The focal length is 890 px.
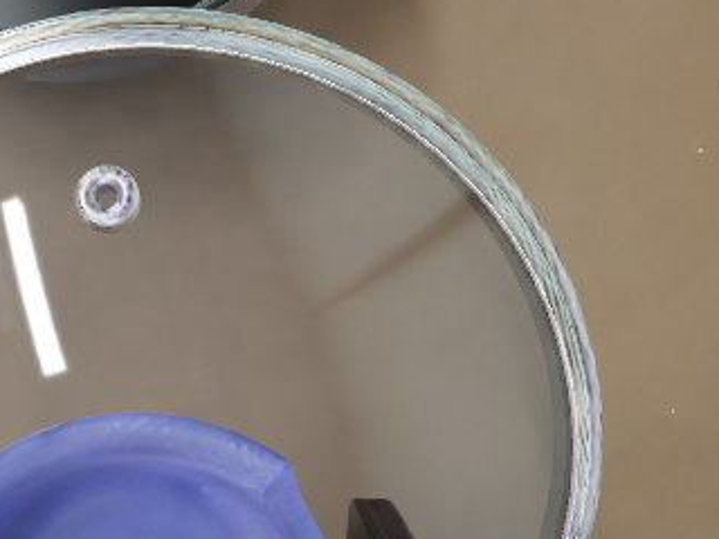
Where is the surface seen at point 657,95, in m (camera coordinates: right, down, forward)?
(0.109, -0.065, 0.313)

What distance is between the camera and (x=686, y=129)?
316mm

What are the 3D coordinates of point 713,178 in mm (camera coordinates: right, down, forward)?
(133, -37, 320)

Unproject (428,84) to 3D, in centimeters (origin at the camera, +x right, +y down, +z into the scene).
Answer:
(2.4, -6.2, 29.7)

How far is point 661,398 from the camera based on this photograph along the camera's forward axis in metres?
0.327

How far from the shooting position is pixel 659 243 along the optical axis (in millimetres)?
319

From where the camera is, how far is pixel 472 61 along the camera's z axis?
29.9cm

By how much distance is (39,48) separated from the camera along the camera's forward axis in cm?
13.5

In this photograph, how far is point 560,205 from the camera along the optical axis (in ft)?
1.019

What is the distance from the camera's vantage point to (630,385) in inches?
12.73

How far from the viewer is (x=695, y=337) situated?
0.326m

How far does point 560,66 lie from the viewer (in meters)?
0.305
